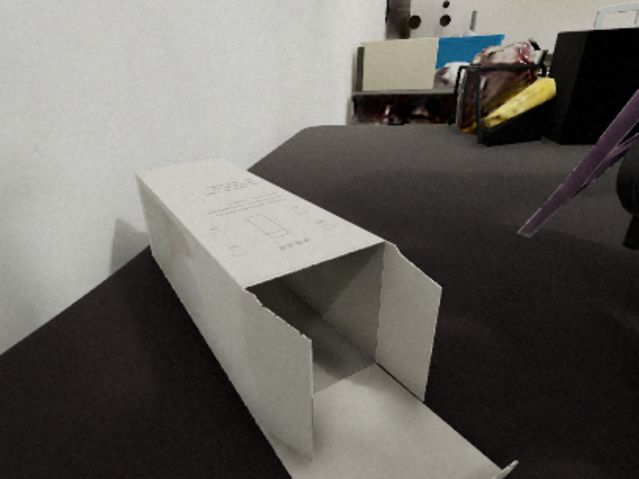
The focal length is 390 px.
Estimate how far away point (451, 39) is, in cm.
136.8
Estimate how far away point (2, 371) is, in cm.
19.9
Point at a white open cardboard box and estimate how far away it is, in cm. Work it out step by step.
Position in the image: (221, 232)
Edge pixels: (235, 389), (424, 272)
Apparent span = √((424 − 235)² + (389 − 272)²) = 222 px
True span ≈ 9.1 cm
Depth = focal length × true span / apparent span = 390 × 9.1 / 222 = 16.0 cm
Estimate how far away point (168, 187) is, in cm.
23.9
